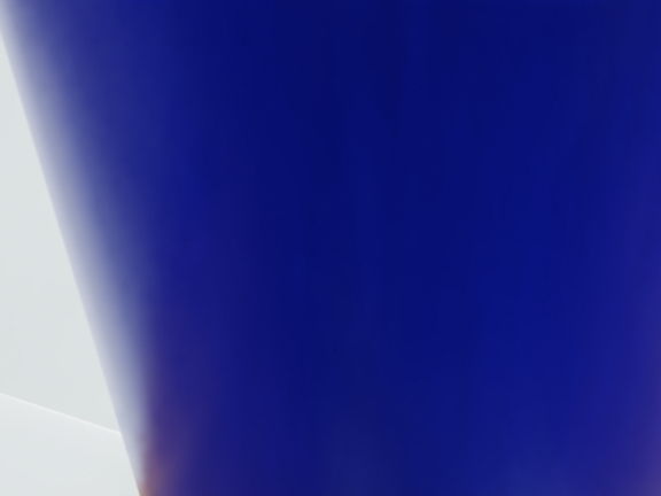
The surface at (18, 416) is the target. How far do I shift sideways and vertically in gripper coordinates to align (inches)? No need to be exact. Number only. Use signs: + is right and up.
[-3, -1]
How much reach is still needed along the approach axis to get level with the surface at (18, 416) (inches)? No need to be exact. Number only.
2
